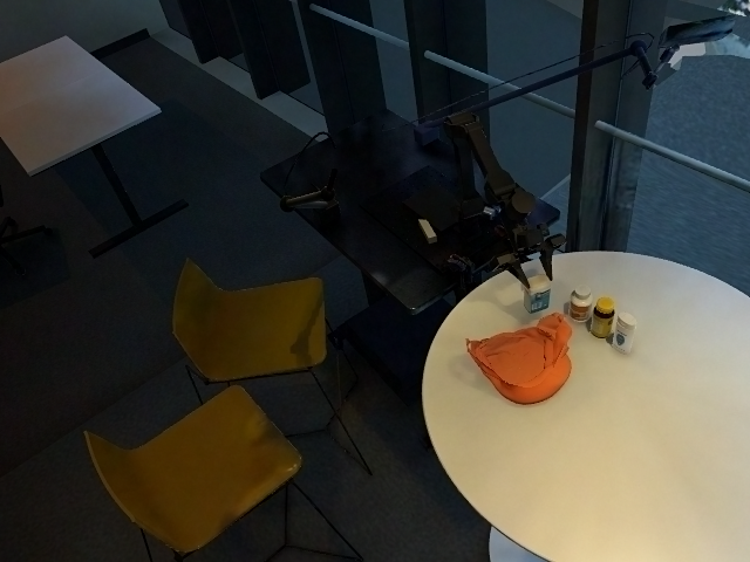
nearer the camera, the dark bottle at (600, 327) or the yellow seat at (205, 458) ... The dark bottle.
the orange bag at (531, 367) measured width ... 20 centimeters.
